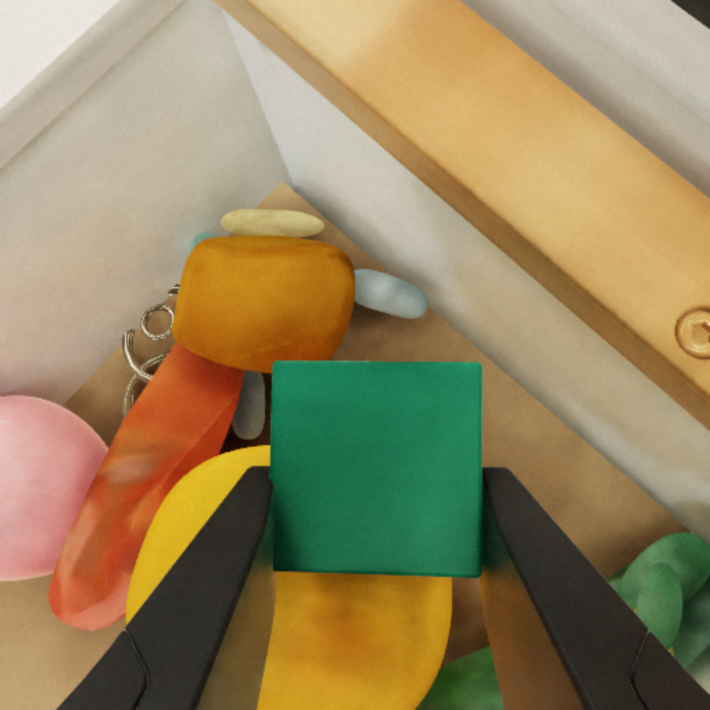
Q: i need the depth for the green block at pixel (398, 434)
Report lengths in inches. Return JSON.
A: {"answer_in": 4.2}
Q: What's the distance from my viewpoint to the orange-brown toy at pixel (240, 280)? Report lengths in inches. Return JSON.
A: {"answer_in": 6.7}
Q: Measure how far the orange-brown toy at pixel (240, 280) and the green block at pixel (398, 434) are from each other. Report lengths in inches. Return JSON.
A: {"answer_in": 3.0}
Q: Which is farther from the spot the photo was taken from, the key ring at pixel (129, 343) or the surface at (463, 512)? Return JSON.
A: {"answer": "key ring at pixel (129, 343)"}
